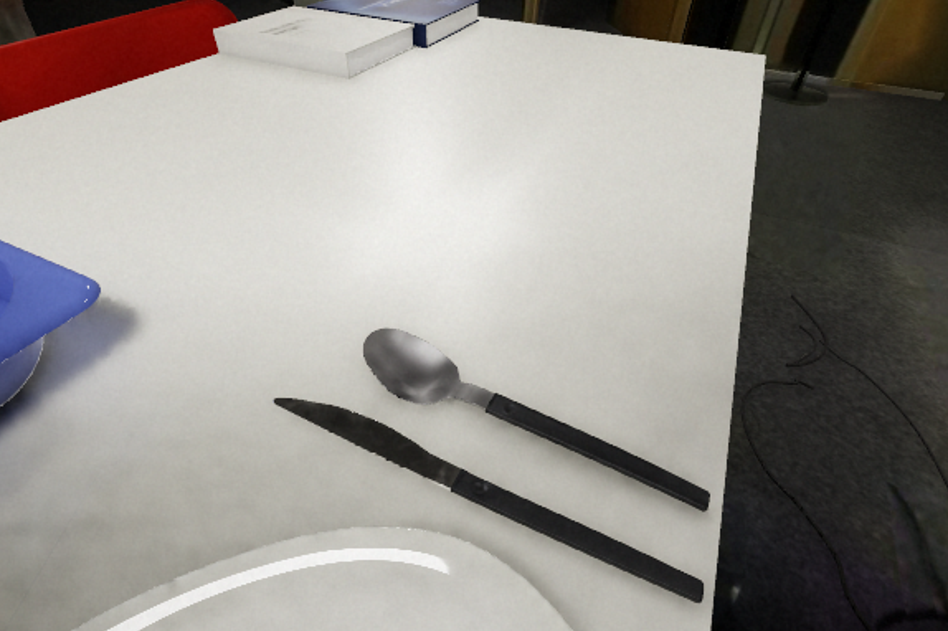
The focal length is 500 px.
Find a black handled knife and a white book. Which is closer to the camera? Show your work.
Black handled knife: pixel (469, 489), depth ≈ 23.2 cm
White book: pixel (329, 43), depth ≈ 68.4 cm
Compare the depths: 23.2 < 68.4
Answer: black handled knife
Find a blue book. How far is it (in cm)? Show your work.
Pixel: (410, 5)
Edges: (307, 5), (470, 26)
Size in the image = √((470 − 307)² + (26 − 5)²) = 164 px
True size ≈ 28.2 cm
Distance from the camera = focal length × true size / size in the image = 500 × 28.2 / 164 = 86.0 cm
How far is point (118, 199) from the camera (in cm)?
42.6
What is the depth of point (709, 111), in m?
0.617
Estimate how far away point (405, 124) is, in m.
0.563
